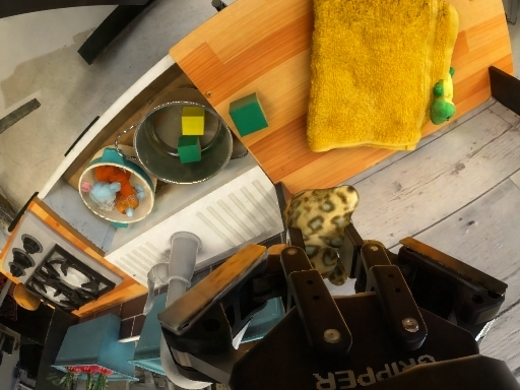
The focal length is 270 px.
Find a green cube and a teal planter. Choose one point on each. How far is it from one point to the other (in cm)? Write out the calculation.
Green cube: pixel (252, 117), depth ≈ 24.5 cm
Teal planter: pixel (89, 338), depth ≈ 41.9 cm
Difference across the image ≈ 49.7 cm
Depth difference = 41.9 - 24.5 = 17.4 cm
Distance = √(difference across the image² + depth difference²) = √(49.7² + 17.4²) = 52.7 cm
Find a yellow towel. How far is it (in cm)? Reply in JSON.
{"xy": [390, 40], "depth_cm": 20.5}
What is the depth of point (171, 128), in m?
0.37
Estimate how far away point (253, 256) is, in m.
0.11
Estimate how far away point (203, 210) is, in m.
0.35
